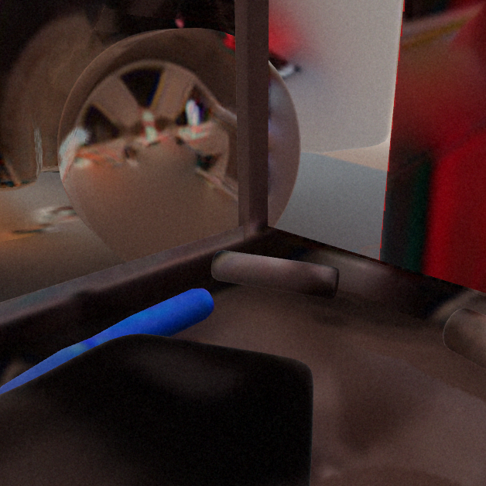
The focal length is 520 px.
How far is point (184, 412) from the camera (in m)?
0.212
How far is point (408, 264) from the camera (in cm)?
62.3
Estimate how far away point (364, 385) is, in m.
0.391
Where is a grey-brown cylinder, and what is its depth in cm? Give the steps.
Location: (228, 265)
Opposite edges: (212, 263), (338, 283)
Apparent size = sqrt((338 - 212)^2 + (283 - 263)^2) = 128 px
Real size ≈ 13.4 cm
Distance from the camera = focal length * real size / apparent size = 520 * 13.4 / 128 = 54.4 cm
